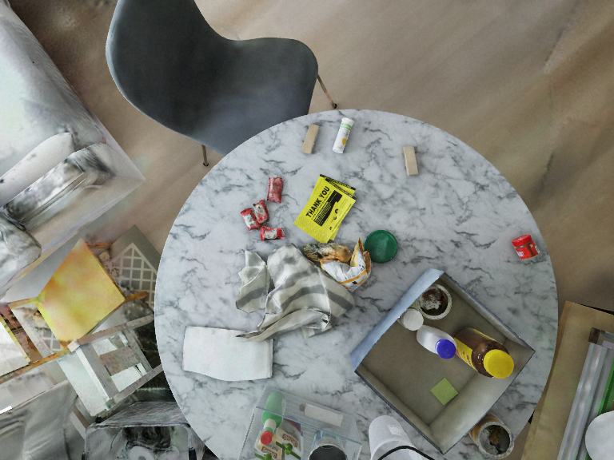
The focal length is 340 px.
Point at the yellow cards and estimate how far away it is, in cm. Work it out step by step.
Pixel: (316, 217)
Endpoints: (309, 234), (340, 187)
Span in the image = √((340 - 309)² + (234 - 187)²) = 56 px
Actual span ≈ 15.0 cm
Distance = focal length × actual span / span in the image = 340 × 15.0 / 56 = 91.1 cm
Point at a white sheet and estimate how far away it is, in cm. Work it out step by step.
Pixel: (197, 348)
Endpoints: (183, 351), (272, 359)
Span in the image = √((272 - 183)² + (359 - 351)²) = 89 px
Actual span ≈ 23.6 cm
Distance = focal length × actual span / span in the image = 340 × 23.6 / 89 = 90.2 cm
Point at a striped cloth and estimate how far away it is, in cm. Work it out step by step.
Pixel: (306, 292)
Endpoints: (238, 295), (345, 287)
Span in the image = √((345 - 238)² + (295 - 287)²) = 107 px
Actual span ≈ 27.0 cm
Distance = focal length × actual span / span in the image = 340 × 27.0 / 107 = 85.8 cm
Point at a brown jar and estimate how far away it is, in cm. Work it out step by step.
Pixel: (473, 341)
Endpoints: (469, 364), (486, 335)
Span in the image = √((486 - 469)² + (364 - 335)²) = 34 px
Actual span ≈ 7.8 cm
Distance = focal length × actual span / span in the image = 340 × 7.8 / 34 = 78.0 cm
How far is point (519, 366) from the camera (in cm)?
76.0
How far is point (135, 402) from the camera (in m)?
1.642
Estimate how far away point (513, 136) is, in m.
1.623
